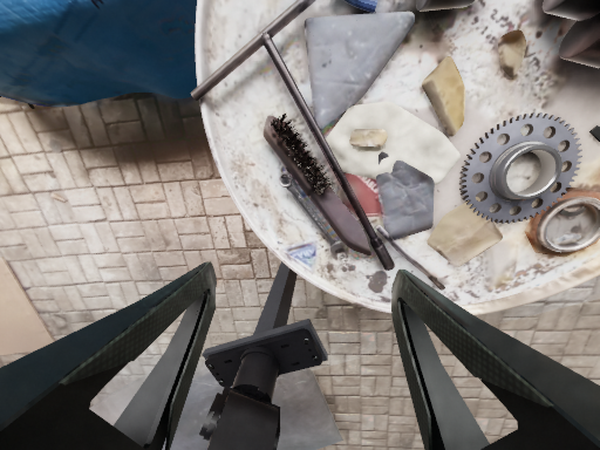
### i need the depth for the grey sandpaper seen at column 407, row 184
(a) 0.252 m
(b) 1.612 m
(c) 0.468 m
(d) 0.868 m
a

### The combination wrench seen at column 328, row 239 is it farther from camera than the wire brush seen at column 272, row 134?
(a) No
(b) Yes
b

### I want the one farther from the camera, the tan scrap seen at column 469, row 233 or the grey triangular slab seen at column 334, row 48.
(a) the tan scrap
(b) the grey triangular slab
a

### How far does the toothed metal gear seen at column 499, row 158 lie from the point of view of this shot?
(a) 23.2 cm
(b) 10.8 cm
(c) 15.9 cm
a

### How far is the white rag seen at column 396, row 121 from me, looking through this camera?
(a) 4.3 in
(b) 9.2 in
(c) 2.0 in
b

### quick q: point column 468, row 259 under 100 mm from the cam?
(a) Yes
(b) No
b

